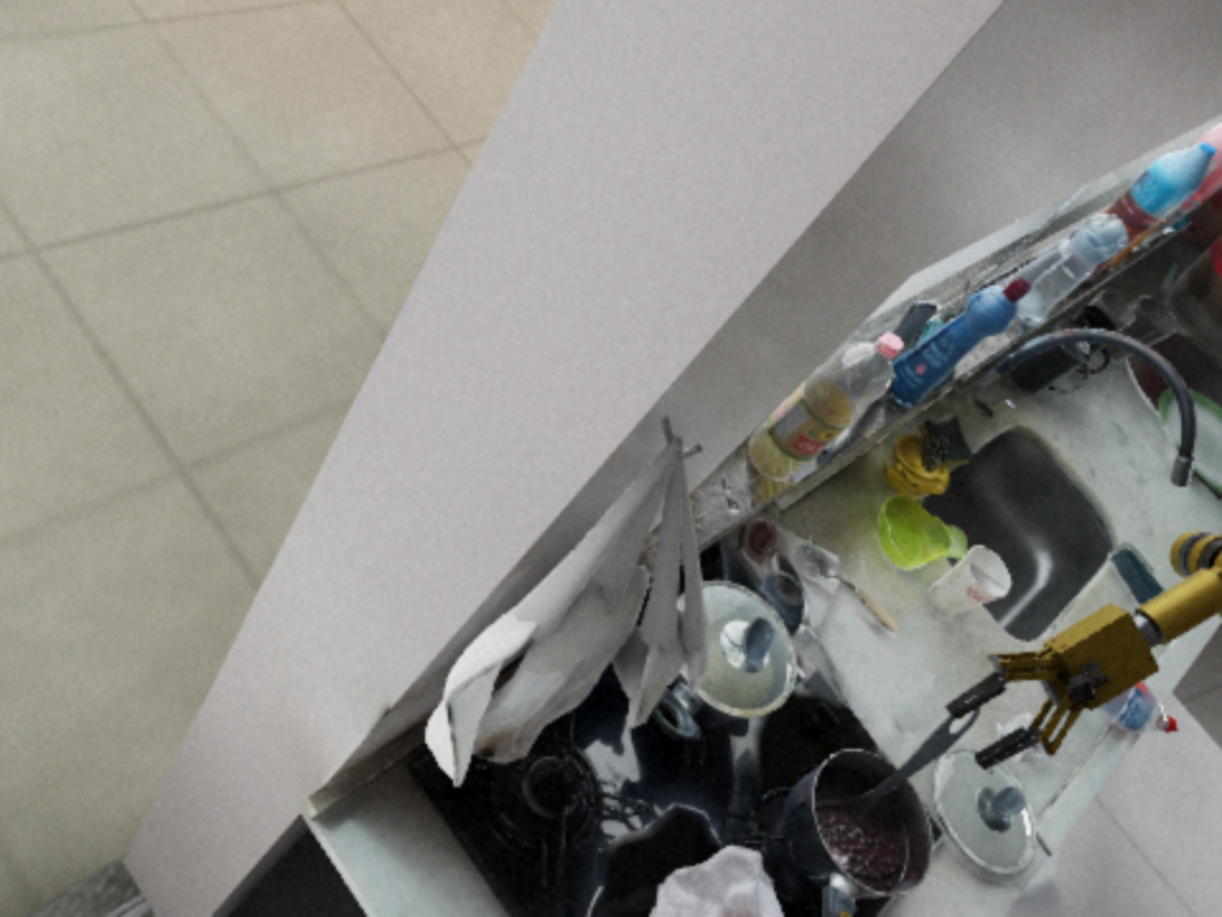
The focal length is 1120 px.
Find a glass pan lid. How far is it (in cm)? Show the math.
Position in the image: (999, 821)
Opposite edges: (938, 764), (1032, 858)
Apparent size = √((1032 - 938)² + (858 - 764)²) = 133 px
Real size ≈ 17.1 cm
Distance from the camera = focal length × real size / apparent size = 1120 × 17.1 / 133 = 144.0 cm
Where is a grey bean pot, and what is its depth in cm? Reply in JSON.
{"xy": [823, 841], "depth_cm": 123.2}
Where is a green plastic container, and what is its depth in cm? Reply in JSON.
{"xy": [899, 518], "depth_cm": 177.8}
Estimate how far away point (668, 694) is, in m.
1.254
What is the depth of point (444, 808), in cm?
121.6
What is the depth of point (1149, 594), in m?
1.934
